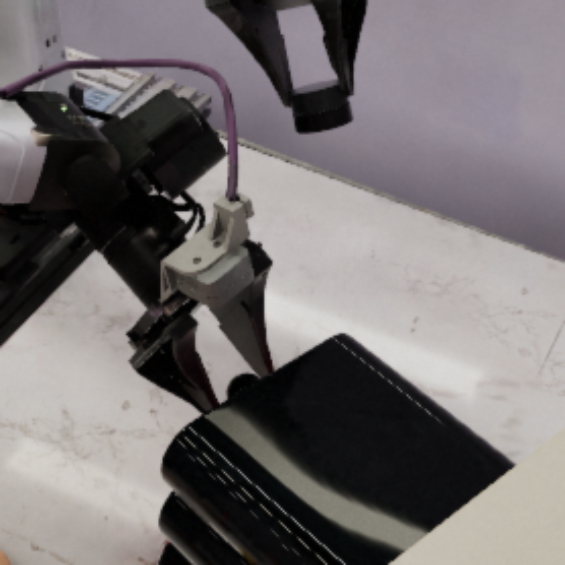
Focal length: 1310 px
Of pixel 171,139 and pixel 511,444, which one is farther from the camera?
pixel 511,444
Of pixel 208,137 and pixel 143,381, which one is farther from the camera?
pixel 143,381
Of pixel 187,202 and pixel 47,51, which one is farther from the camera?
pixel 47,51
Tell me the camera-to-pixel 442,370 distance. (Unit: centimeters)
It's about 127 cm away.
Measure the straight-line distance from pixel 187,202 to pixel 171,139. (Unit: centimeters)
The distance is about 6 cm.
